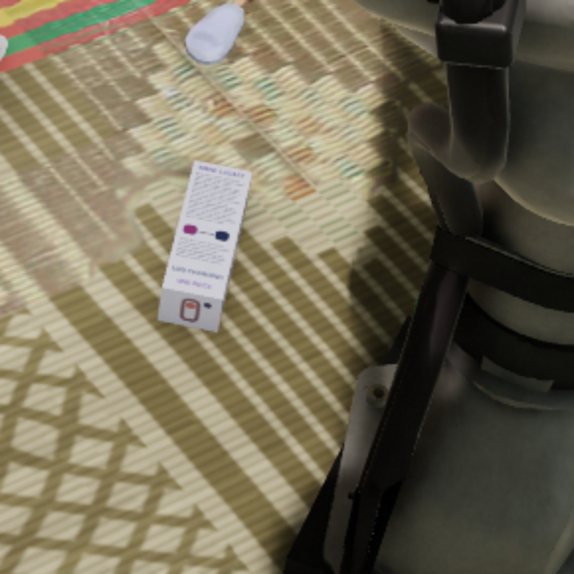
What's the z-distance of the wooden-handled utensil near 212,50 from the camera?
1. 1 ft
2. 6 ft
3. 3 ft

2

How distant is the small white product box near 222,194 from the surface at 569,200?
1. 2 ft
2. 1 ft

1

the depth at the small white product box near 222,194?
1. 11 ft
2. 5 ft

2

At what distance from the camera does the surface at 444,181 appear?
1. 4 ft
2. 15 ft
3. 26 ft
4. 8 ft

1

Which is closer to the camera if you compare the surface at 569,200 and the surface at 495,189?
1. the surface at 495,189
2. the surface at 569,200

2

Tell me how far into the scene the surface at 456,430 sits, measured from the camera.
1. 3 ft
2. 5 ft
3. 8 ft
4. 14 ft

2

Could you estimate how far the surface at 442,440 is from the camera?
1. 1 ft
2. 2 ft
3. 3 ft
4. 5 ft

4

